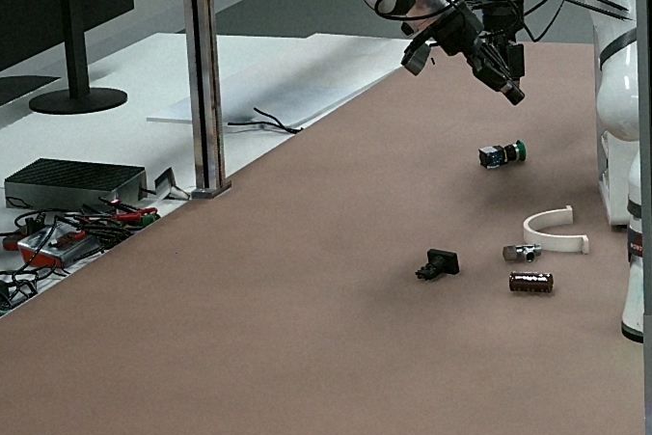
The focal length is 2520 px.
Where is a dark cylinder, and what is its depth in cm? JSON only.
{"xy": [537, 283], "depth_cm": 377.3}
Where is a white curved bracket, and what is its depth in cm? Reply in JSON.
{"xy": [549, 220], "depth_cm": 411.3}
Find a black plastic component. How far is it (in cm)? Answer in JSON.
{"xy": [446, 263], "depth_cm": 388.9}
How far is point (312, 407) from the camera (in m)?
3.368
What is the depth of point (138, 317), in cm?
376.2
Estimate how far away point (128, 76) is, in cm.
534.3
